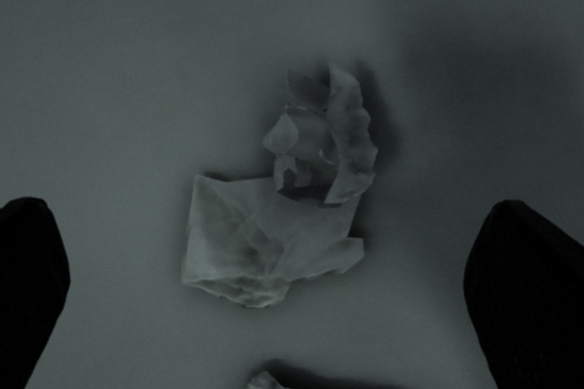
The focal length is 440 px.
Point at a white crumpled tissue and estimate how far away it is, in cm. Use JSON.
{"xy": [306, 166], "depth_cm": 13.9}
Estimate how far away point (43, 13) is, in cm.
17.7
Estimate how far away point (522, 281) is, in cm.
6.6
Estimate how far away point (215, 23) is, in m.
0.176
